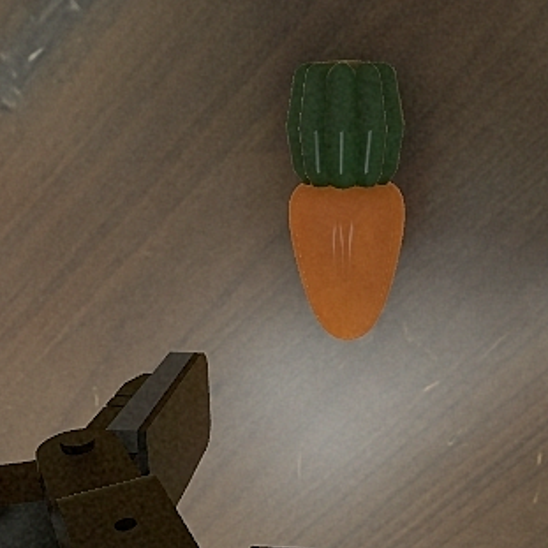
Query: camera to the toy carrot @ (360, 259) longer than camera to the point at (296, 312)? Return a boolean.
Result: False
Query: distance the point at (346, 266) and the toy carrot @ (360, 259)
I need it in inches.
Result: 0.2 inches
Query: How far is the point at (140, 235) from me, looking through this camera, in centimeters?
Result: 28.2 centimeters
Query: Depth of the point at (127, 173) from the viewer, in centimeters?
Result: 27.6 centimeters
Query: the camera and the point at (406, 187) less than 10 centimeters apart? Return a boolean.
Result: False
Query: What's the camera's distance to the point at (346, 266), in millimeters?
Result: 232 millimeters
